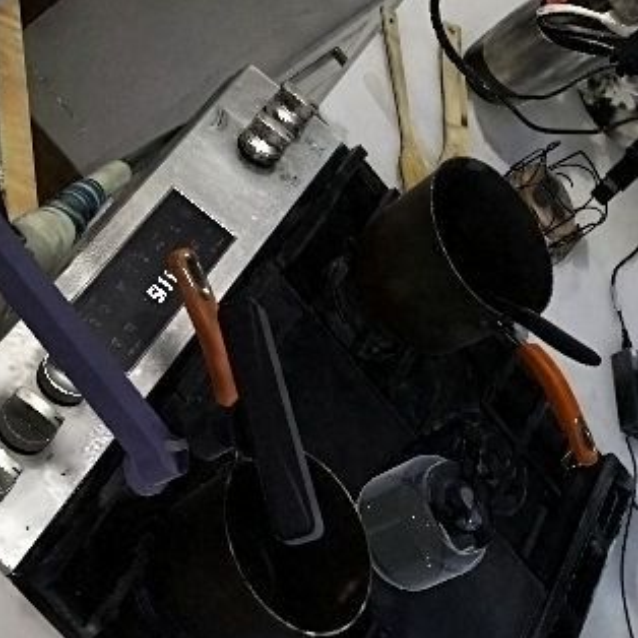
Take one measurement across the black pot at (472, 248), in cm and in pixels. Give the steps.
Actual size ≈ 32.7 cm
Opposite edges: (401, 195), (595, 443)
Size in the image = √((595 − 401)² + (443 − 195)²) = 315 px
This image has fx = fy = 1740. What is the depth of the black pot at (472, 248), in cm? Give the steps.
Depth = focal length × actual size ÷ size in the image = 1740 × 32.7 ÷ 315 = 180.6 cm
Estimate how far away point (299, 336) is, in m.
1.756
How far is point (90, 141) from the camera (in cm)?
278.6
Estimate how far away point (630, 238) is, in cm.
237.4
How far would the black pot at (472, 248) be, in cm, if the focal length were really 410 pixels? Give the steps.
Depth = focal length × actual size ÷ size in the image = 410 × 32.7 ÷ 315 = 42.6 cm
